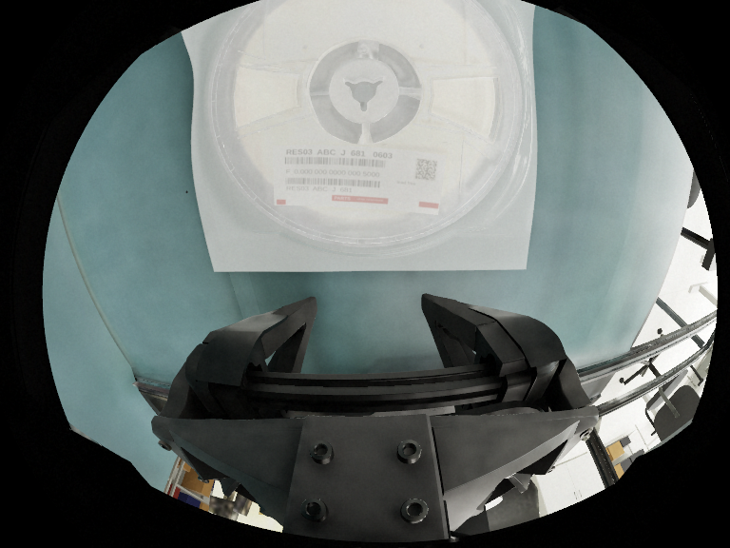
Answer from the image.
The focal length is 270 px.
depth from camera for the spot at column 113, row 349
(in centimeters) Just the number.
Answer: 22.8
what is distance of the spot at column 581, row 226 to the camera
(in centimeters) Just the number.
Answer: 15.8
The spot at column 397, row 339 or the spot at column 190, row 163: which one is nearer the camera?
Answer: spot at column 190, row 163
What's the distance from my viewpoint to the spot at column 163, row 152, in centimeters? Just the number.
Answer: 13.4
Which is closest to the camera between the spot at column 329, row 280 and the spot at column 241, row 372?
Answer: spot at column 241, row 372
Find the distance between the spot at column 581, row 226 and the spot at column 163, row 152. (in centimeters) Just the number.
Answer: 31.4
